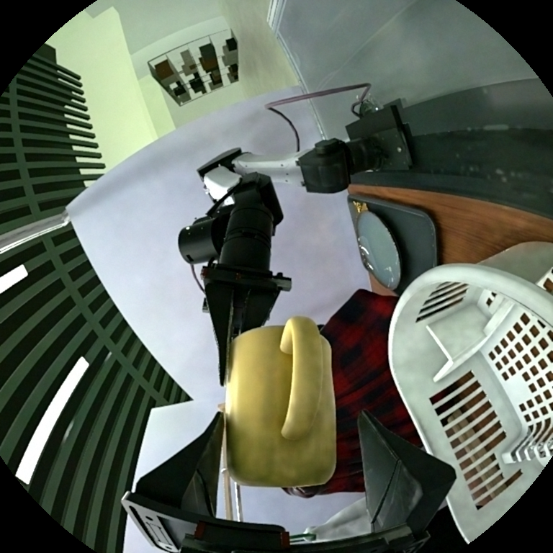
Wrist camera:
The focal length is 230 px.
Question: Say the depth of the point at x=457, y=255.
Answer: 28.2 cm.

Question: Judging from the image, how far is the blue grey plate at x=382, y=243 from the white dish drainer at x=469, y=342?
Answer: 34.6 cm.

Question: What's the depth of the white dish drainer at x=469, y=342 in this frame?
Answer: 22.8 cm.

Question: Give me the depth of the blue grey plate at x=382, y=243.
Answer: 52.7 cm.

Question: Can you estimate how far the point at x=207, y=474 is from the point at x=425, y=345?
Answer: 35.5 cm.

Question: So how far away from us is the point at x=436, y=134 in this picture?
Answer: 21.2 cm.

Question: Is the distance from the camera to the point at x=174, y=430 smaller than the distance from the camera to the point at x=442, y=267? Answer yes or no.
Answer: No.

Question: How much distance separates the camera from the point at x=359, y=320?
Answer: 38.0 cm.

